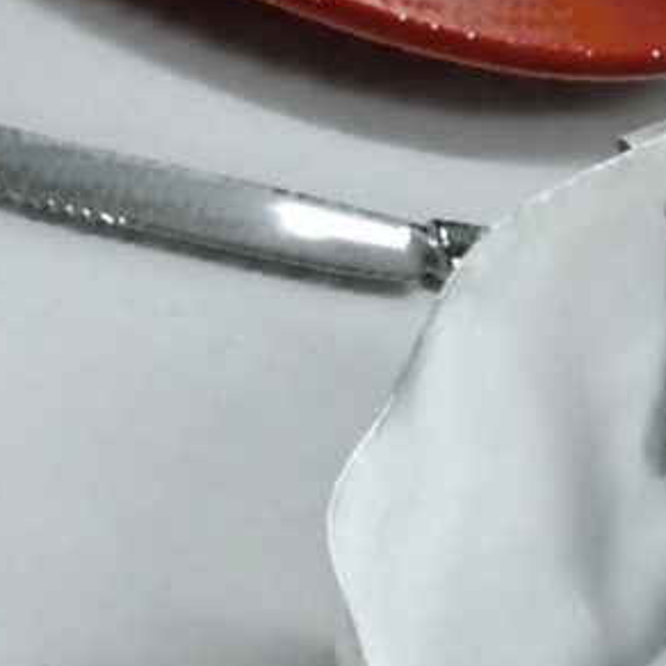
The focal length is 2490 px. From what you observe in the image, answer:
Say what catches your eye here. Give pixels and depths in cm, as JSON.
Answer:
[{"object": "knife", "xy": [122, 181], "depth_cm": 36.7}]

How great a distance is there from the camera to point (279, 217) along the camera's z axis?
0.38 m

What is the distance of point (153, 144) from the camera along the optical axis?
386 mm

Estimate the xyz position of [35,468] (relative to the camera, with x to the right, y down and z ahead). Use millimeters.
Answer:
(-38, 17, 320)

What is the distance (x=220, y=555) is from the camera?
12.82 inches

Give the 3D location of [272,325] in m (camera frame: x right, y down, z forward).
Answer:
(-0.009, -0.001, 0.368)

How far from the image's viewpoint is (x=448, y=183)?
1.379 feet

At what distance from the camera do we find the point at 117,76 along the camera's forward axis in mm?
395

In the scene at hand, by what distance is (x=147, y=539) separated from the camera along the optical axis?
1.053 ft

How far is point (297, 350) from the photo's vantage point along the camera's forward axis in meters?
0.37

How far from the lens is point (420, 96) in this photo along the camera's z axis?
1.432 ft
